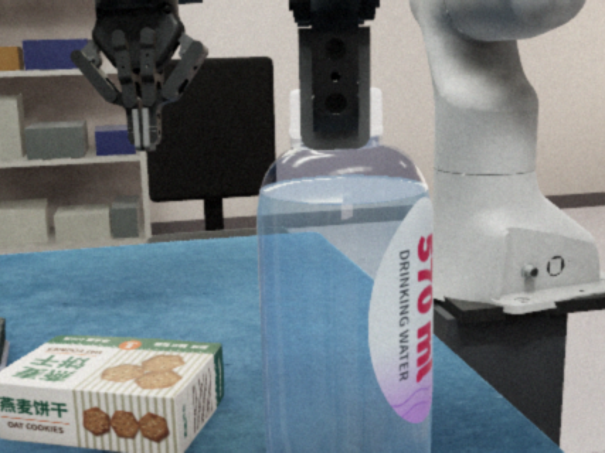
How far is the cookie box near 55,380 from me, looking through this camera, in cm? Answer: 55.2 cm
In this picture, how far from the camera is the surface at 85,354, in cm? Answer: 59.8 cm
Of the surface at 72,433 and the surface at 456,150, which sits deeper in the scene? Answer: the surface at 456,150
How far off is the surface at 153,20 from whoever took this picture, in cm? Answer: 67.6 cm
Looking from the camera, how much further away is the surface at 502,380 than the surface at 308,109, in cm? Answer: 59.8 cm
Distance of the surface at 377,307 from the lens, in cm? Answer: 24.2 cm
